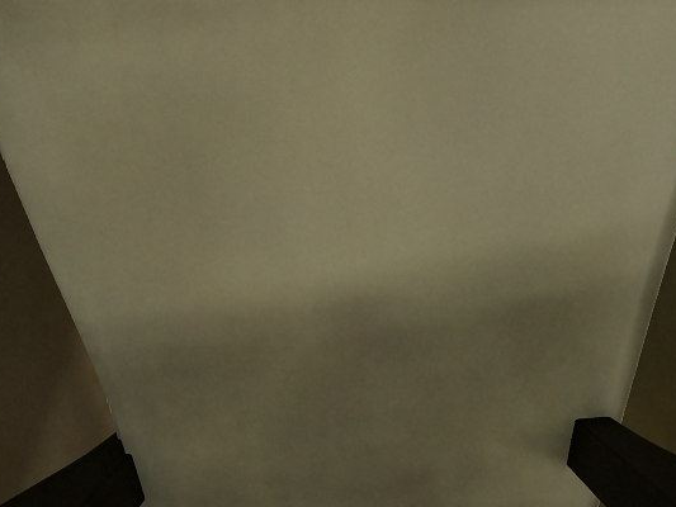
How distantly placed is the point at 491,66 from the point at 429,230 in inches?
0.79

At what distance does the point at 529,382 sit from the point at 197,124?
0.200 feet

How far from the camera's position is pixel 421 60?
0.06m

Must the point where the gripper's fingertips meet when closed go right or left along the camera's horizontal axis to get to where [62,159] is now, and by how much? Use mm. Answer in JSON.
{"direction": "left", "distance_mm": 33}

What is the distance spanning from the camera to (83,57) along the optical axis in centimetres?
5.0

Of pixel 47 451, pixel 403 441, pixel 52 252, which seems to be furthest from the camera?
pixel 47 451

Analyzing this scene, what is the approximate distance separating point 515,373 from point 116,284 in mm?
58

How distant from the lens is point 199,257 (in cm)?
6.4

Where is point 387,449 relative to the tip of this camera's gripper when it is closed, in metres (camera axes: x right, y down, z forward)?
(0.003, 0.000, -0.030)

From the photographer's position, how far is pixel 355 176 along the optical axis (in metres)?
0.06

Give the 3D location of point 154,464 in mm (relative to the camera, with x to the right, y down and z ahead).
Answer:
(-28, 32, 81)

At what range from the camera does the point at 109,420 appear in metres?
0.19

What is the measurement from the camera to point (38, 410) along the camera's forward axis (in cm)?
14.4

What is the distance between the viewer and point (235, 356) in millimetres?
73

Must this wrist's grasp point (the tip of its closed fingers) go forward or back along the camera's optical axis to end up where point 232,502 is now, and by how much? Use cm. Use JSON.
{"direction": "back", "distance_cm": 2.8}

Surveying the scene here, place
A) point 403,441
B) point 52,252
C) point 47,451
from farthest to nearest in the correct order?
point 47,451 > point 403,441 > point 52,252

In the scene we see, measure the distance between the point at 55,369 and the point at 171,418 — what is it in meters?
0.10

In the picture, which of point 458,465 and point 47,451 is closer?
point 458,465

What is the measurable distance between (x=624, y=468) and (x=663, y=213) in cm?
3.5

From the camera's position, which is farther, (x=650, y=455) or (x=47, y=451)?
(x=47, y=451)

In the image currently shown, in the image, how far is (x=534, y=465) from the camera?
0.09 m

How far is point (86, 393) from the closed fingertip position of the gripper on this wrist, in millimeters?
107

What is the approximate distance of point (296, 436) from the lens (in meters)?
0.08

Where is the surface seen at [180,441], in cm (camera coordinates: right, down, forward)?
(-2.3, 2.8, 8.0)

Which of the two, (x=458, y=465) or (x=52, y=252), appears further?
(x=458, y=465)

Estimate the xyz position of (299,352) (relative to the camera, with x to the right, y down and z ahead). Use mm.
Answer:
(-5, 14, 74)

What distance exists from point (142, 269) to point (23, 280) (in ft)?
0.33
